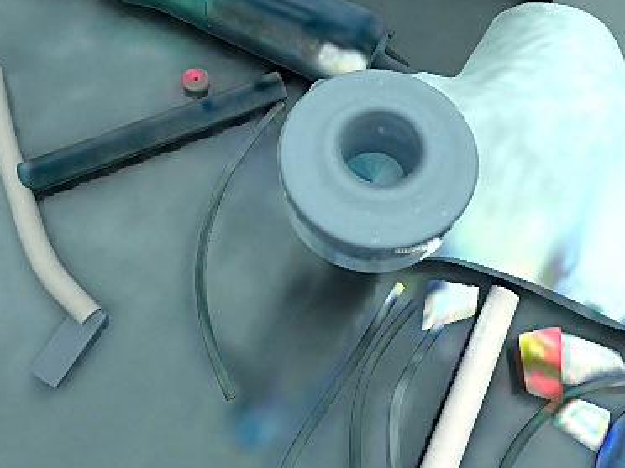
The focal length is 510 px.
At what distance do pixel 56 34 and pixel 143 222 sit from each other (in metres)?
0.157

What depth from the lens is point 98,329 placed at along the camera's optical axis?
0.301 meters

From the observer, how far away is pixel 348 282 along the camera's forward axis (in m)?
0.308

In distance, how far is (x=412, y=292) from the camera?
305 millimetres

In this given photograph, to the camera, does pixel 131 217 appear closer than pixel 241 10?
No

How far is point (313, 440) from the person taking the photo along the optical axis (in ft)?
0.952

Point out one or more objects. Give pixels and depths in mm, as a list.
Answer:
- wrapper [541, 344]: 274 mm

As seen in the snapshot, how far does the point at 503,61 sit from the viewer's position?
10.64 inches

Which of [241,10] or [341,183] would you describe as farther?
[241,10]

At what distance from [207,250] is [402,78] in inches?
8.06

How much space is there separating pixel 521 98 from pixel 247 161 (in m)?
0.172

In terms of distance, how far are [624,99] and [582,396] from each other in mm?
165

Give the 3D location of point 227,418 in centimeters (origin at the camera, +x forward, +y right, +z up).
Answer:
(29.5, -4.1, -9.1)

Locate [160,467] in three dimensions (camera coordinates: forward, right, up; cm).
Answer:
(29.1, -7.2, -11.0)

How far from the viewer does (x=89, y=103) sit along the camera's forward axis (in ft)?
1.125

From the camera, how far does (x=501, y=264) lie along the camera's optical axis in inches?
10.72

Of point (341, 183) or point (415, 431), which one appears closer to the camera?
point (341, 183)

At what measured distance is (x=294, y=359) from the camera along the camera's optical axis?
0.983ft
